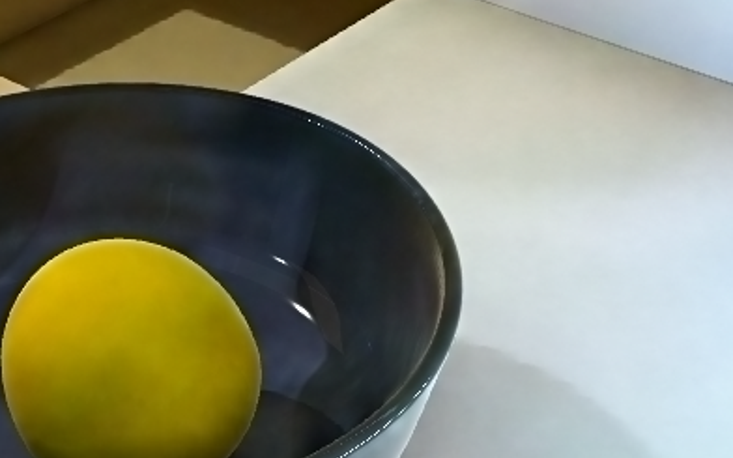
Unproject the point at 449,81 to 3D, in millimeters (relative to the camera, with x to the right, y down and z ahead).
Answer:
(33, -58, 651)

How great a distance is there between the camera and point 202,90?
0.500 metres

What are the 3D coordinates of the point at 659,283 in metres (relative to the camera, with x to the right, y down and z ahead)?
(0.095, 0.017, 0.545)

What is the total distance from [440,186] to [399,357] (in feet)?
0.495

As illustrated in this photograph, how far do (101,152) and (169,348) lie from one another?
0.121m

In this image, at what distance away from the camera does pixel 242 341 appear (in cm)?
41.9

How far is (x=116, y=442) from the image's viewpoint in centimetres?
39.9

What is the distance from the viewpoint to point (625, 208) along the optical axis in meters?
0.580

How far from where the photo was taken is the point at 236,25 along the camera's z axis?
3.904 feet

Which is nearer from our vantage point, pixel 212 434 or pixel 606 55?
pixel 212 434

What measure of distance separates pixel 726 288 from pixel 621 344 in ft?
0.160

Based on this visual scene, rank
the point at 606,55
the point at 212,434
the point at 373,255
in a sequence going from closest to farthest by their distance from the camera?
the point at 212,434, the point at 373,255, the point at 606,55

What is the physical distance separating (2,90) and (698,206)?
415 mm

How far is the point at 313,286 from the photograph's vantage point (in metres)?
0.491

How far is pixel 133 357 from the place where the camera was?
39.9 centimetres

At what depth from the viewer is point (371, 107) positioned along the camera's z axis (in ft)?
2.073

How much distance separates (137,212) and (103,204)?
0.011m

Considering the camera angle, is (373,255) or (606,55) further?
(606,55)

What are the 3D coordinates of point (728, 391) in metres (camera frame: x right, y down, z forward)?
(0.107, 0.048, 0.501)

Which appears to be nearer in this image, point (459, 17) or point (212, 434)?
point (212, 434)

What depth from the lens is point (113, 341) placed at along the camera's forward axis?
1.313ft

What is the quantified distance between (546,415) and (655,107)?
19.1 cm

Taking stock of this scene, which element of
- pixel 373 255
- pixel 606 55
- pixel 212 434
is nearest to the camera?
pixel 212 434
